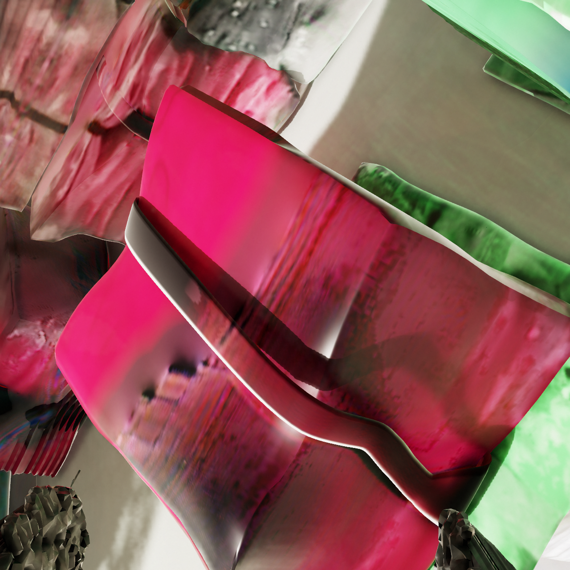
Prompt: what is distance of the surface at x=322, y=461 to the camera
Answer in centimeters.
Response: 25.7 cm.

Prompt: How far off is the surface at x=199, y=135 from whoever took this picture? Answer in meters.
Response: 0.326 m.

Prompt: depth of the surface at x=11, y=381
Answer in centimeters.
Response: 59.8 cm.

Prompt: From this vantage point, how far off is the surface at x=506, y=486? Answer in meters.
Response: 0.285 m.

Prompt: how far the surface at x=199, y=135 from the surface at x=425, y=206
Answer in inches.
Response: 5.3 in.

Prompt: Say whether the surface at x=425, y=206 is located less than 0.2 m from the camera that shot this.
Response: No.

